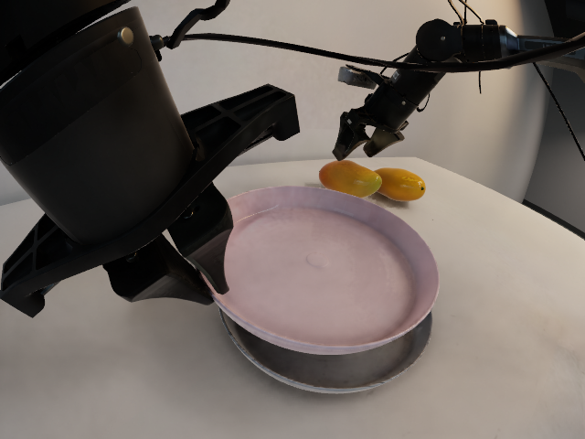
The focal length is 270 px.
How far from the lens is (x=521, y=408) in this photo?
0.122 metres

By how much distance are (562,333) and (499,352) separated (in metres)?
0.128

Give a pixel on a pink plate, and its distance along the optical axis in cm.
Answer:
(331,265), 20.2 cm

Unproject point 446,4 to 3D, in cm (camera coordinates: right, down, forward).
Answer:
(59.2, -82.7, 68.1)

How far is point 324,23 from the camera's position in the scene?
1.709 ft

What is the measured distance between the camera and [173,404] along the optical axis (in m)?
0.132

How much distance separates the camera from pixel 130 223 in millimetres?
65

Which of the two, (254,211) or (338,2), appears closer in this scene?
(254,211)

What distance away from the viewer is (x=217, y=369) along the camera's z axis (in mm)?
163

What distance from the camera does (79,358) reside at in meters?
0.140

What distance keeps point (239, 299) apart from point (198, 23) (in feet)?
1.646

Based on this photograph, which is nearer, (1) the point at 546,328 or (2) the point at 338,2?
(1) the point at 546,328

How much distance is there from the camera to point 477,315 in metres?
0.223

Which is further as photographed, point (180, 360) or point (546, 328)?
point (546, 328)

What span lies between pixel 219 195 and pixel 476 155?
1.691 m

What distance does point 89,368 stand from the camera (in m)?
0.136

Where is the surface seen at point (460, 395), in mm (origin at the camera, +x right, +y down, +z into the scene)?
(127, 133, 146)

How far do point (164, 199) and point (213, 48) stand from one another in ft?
1.649
